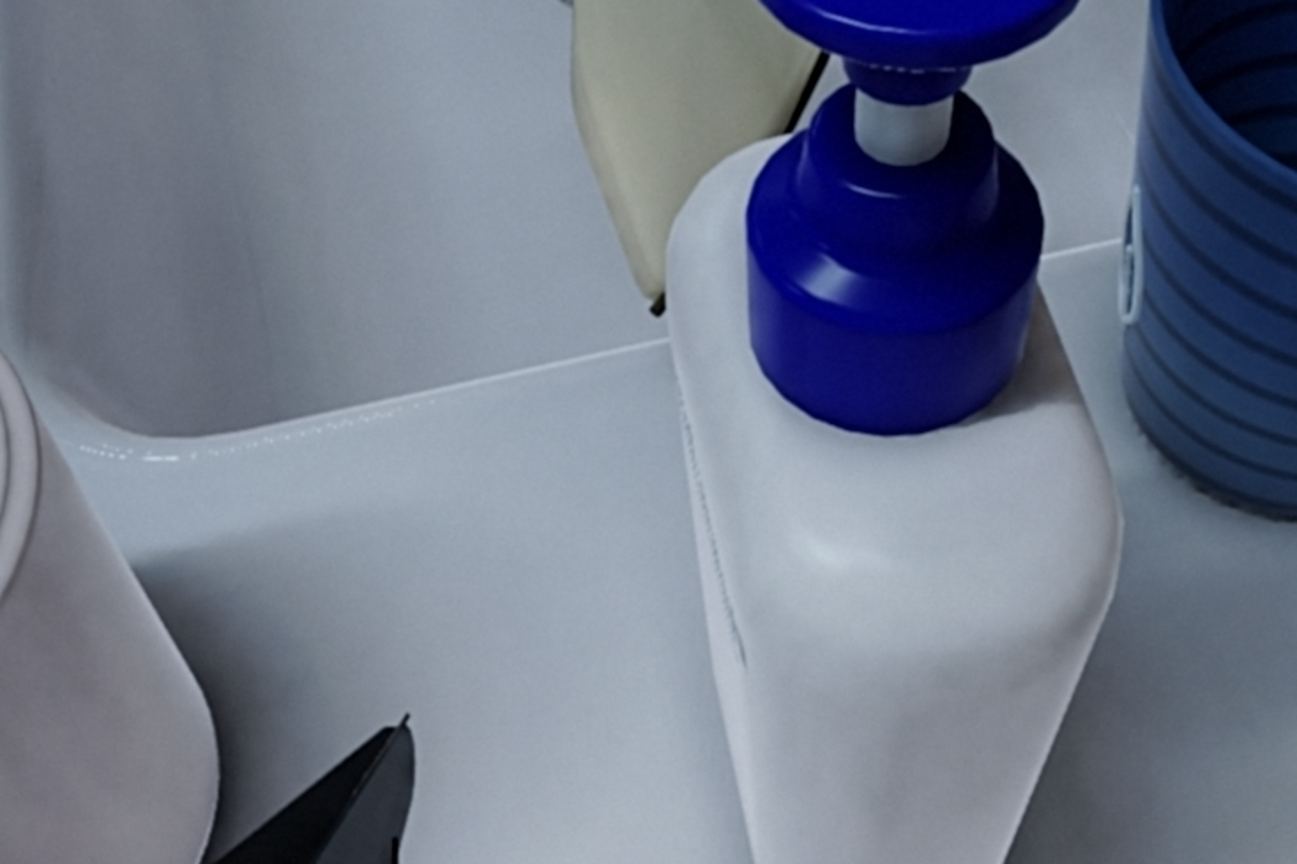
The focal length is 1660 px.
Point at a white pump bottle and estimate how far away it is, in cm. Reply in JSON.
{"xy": [854, 553], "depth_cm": 16.8}
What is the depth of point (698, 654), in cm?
28.9
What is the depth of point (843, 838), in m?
0.212
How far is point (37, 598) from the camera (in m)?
0.200
